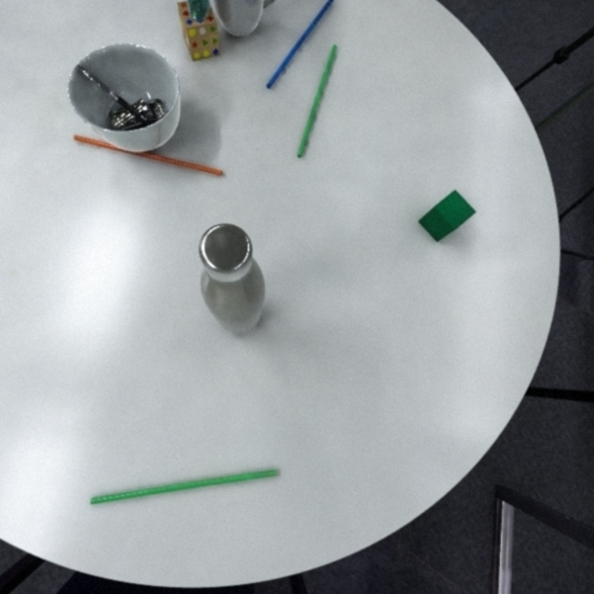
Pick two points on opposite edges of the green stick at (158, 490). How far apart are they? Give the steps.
Actual size ~ 24.9 cm
Opposite edges: (89, 501), (276, 472)
Apparent size = sqrt((276 - 89)**2 + (501 - 472)**2) = 189 px
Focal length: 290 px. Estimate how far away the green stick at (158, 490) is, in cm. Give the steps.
Depth = focal length * actual size / apparent size = 290 * 24.9 / 189 = 38.2 cm
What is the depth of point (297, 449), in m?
0.424
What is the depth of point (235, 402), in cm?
42.9
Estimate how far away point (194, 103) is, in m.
0.516
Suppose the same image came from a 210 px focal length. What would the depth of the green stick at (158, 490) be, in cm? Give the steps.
Depth = focal length * actual size / apparent size = 210 * 24.9 / 189 = 27.7 cm
